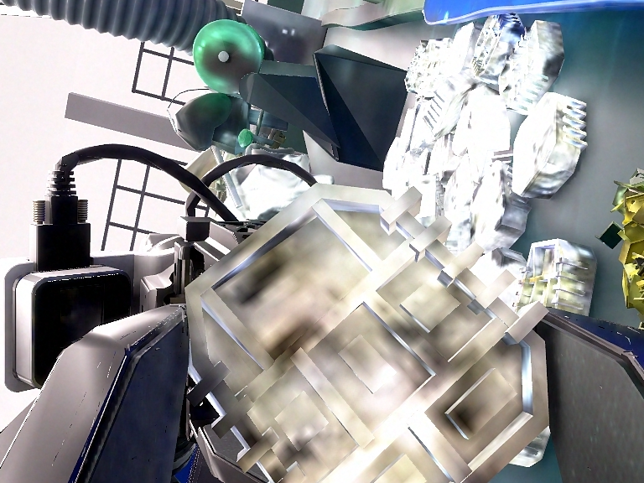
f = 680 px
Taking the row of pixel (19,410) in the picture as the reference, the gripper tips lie above it.
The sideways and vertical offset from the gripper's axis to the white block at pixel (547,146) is 10.2 centimetres right and 4.9 centimetres down.
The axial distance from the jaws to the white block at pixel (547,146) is 21.7 centimetres.
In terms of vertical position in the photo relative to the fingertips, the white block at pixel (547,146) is further up.
